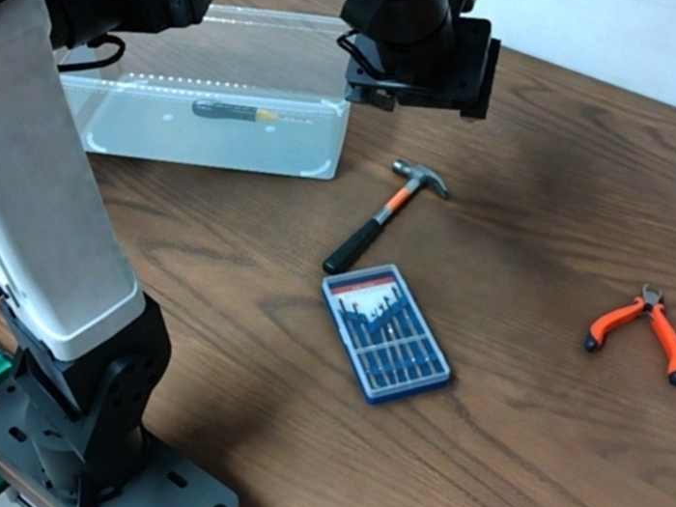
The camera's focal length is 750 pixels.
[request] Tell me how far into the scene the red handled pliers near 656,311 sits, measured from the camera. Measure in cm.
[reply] 66.3 centimetres
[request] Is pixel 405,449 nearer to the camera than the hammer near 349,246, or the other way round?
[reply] pixel 405,449
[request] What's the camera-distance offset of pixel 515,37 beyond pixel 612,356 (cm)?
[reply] 36.7 centimetres
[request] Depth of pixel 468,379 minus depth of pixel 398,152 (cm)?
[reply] -22.1 centimetres
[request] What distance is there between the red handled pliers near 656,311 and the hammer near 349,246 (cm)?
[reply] 28.3 centimetres
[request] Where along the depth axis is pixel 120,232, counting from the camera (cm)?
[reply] 73.0 centimetres
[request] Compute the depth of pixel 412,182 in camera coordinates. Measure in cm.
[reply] 78.3 centimetres
